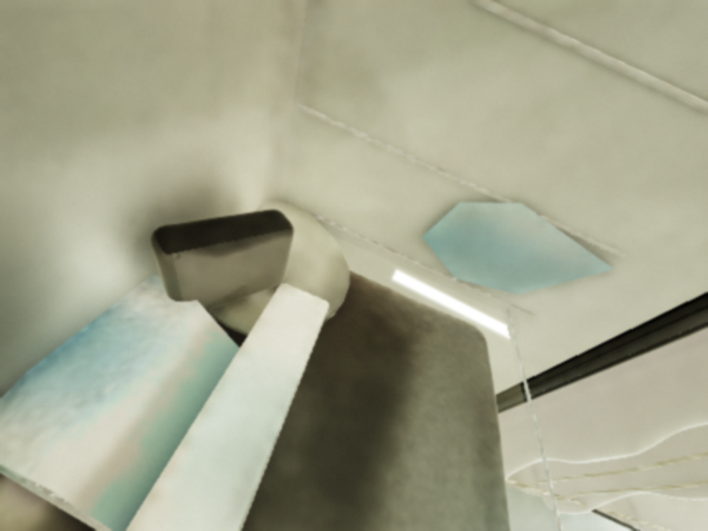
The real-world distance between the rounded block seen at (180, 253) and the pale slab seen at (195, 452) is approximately 76 mm.
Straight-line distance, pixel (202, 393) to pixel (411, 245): 190 mm.
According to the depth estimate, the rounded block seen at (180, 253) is 112 mm from the camera.
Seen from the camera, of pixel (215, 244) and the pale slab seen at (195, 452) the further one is pixel (215, 244).
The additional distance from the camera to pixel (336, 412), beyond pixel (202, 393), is 26 mm.
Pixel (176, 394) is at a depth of 108 mm.
